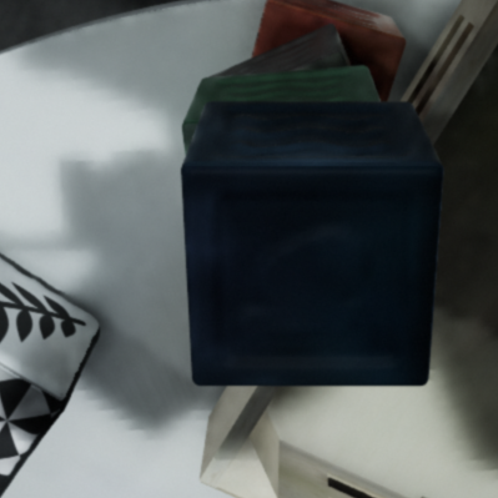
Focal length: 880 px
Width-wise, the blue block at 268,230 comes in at 2.1 in.
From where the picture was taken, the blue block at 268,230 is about 7.2 in away.
